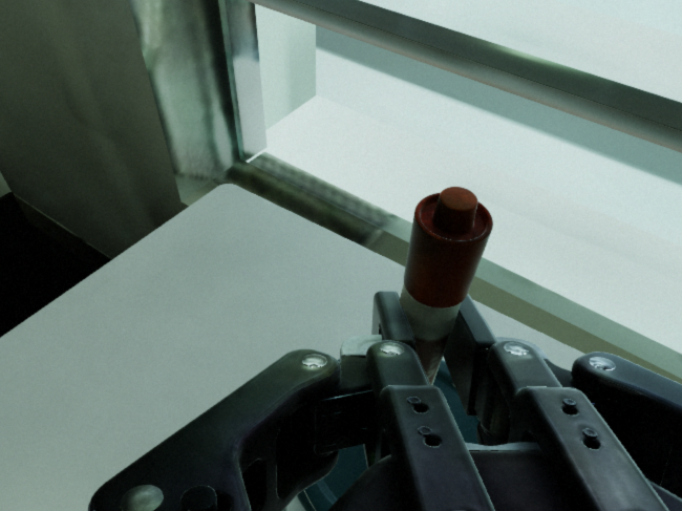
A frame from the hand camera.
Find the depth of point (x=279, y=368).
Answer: 11.2 centimeters.
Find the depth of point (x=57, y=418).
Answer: 31.7 centimeters.
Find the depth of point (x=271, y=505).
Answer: 10.3 centimeters.
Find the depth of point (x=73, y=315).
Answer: 37.0 centimeters.
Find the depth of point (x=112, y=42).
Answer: 79.6 centimeters.
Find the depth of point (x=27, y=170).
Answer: 135.9 centimeters.
